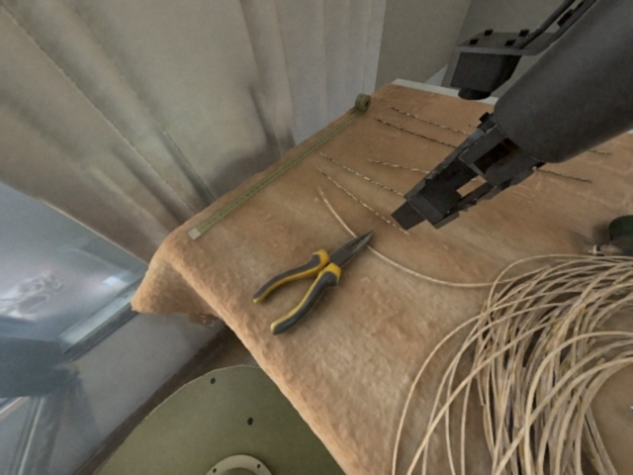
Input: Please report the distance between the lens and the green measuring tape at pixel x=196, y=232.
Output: 0.281 m
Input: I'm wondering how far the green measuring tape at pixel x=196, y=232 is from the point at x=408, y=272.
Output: 0.285 m
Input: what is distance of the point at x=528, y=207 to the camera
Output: 0.256 m
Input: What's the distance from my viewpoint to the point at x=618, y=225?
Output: 0.213 m
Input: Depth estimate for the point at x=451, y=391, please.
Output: 0.164 m
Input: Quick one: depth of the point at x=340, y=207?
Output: 0.285 m
